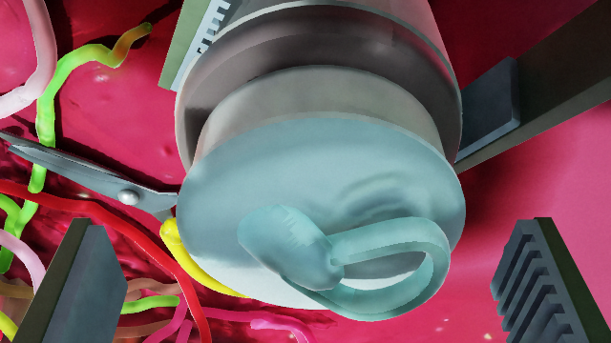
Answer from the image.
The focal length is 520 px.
Measured from the camera, the closer of the scissors at 60,161 and the pale pink strand at 36,23 is the pale pink strand.
Straight-line distance, the scissors at 60,161 to the bright green strand at 130,36: 7.6 centimeters.
The point at 357,146 has a depth from the camera of 10.2 centimeters.
The Euclidean distance from the pale pink strand at 36,23 to the point at 100,26 measures 2.1 centimeters.
